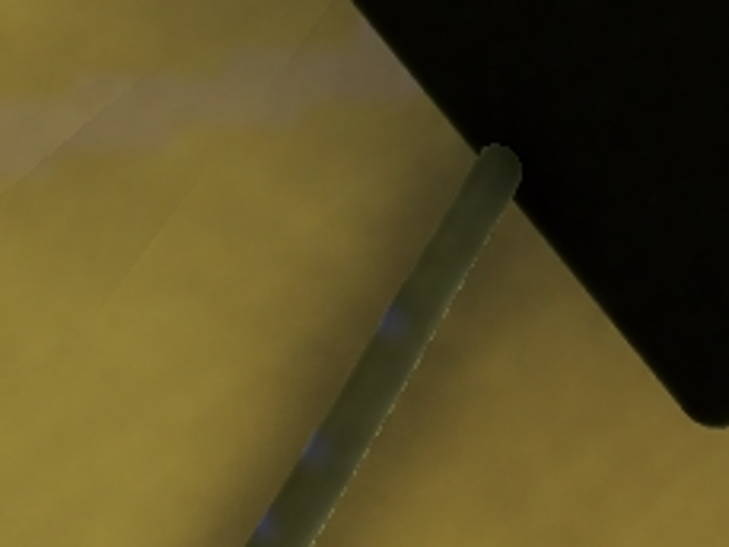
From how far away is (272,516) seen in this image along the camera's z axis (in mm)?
325

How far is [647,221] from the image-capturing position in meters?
0.366

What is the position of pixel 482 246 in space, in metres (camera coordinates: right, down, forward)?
(0.011, -0.003, 0.362)

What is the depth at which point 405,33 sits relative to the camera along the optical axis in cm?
37.3

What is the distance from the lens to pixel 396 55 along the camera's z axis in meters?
0.376

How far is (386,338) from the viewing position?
346mm

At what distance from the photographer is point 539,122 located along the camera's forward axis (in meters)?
0.368

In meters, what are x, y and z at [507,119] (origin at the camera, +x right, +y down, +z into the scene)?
(0.014, -0.015, 0.370)

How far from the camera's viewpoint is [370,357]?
343 mm

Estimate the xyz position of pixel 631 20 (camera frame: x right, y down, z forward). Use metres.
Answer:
(0.025, -0.024, 0.359)

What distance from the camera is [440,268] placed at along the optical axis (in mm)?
355

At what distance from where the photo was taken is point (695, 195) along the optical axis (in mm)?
362
